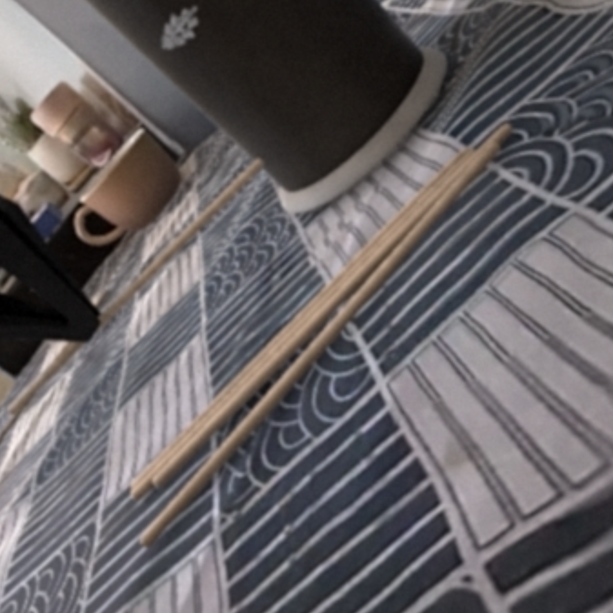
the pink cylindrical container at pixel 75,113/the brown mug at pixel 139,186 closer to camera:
brown mug
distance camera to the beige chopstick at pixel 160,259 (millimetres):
330
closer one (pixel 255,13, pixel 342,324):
pixel 342,324
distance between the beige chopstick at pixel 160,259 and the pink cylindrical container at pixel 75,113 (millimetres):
533
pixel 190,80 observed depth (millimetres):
321
